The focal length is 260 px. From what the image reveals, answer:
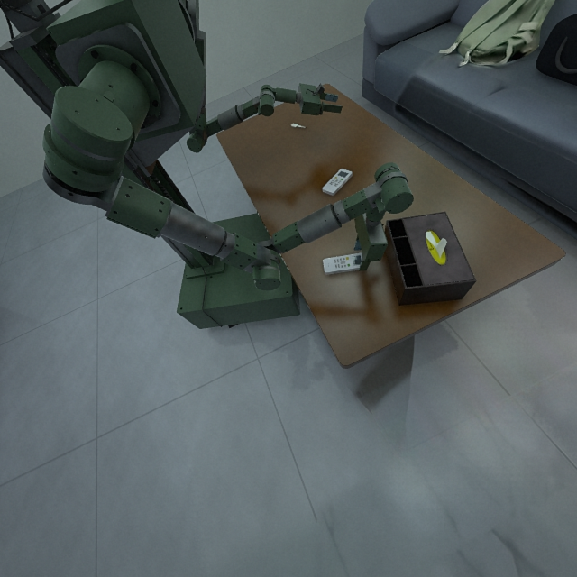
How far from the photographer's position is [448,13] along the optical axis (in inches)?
63.23

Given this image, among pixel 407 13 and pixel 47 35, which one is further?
pixel 407 13

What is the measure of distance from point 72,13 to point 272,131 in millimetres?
953

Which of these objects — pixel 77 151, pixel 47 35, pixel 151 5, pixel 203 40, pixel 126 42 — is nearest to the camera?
pixel 77 151

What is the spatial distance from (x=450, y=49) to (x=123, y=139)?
1955mm

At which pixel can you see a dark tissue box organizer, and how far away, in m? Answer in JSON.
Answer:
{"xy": [406, 233], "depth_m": 0.726}

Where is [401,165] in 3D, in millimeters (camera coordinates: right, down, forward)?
(437, -476, 998)

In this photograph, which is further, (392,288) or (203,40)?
(203,40)

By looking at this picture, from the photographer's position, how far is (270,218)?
100.3cm

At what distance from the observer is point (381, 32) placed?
157.2 centimetres

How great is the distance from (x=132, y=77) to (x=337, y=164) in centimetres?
80.3

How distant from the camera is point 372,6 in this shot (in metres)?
1.571

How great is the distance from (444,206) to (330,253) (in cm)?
40.9

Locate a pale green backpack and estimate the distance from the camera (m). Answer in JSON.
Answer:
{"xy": [485, 43], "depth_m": 1.281}

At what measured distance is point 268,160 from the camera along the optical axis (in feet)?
3.910

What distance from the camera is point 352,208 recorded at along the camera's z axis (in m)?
0.555

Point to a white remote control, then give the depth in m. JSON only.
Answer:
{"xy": [328, 264], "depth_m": 0.823}

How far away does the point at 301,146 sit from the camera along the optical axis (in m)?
1.194

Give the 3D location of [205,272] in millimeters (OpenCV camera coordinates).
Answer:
(-375, -71, 1160)

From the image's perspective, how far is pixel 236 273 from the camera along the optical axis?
3.764 feet
